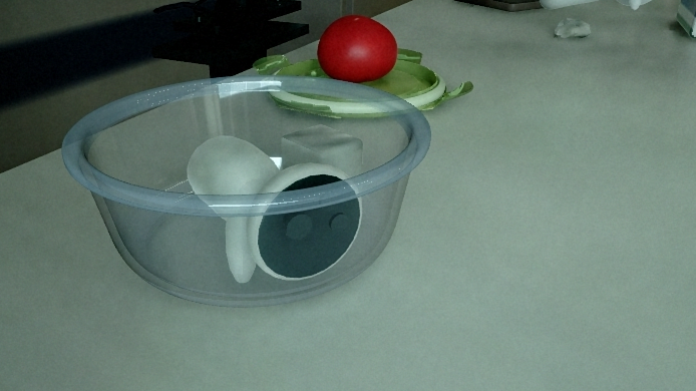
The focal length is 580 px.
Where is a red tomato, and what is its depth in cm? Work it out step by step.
Position in the image: (347, 42)
Opposite edges: (319, 42), (397, 56)
Size in the image = √((397 - 319)² + (56 - 42)²) = 79 px
Physical size ≈ 7.0 cm
Distance from the camera = focal length · physical size / size in the image = 580 · 7.0 / 79 = 51.4 cm
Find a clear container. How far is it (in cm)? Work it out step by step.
Position in the image: (195, 237)
Opposite edges: (90, 191), (404, 191)
Size in the image = 404 - 90 = 314 px
Physical size ≈ 12.6 cm
Distance from the camera = focal length · physical size / size in the image = 580 · 12.6 / 314 = 23.3 cm
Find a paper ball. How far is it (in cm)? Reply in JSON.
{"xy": [583, 31], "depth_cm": 71.7}
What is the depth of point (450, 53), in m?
0.664
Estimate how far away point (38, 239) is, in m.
0.313
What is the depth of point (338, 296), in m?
0.265
